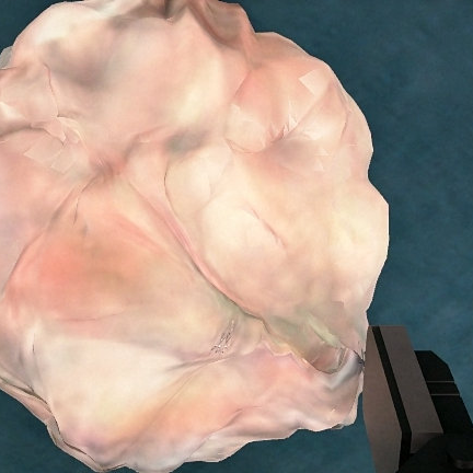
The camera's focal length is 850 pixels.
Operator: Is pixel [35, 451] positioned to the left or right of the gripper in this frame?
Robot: left
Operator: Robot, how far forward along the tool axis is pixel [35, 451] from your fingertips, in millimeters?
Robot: 101 millimeters
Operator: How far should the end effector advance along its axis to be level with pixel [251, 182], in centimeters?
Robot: 2.6 centimeters
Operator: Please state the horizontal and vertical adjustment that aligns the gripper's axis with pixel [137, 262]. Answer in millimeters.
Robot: 5 millimeters to the left; 12 millimeters up
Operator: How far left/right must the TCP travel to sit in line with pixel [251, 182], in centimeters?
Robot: 2.0 centimeters to the right
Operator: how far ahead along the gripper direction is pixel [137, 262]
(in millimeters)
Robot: 16 millimeters
